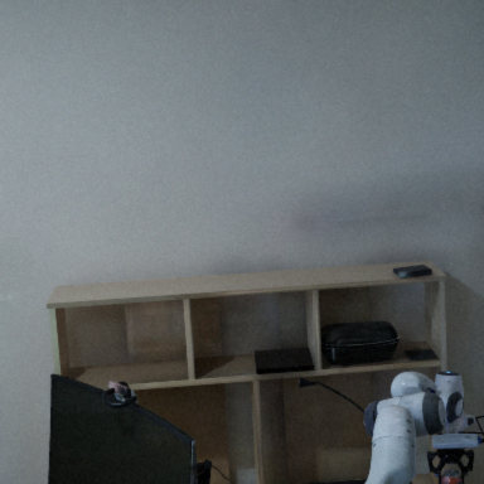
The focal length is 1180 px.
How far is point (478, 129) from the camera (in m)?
3.900
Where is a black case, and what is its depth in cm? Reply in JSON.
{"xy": [359, 344], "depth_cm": 368.1}
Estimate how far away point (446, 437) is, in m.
3.475
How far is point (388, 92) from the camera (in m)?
3.844
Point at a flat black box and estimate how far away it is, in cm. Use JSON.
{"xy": [270, 362], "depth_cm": 372.6}
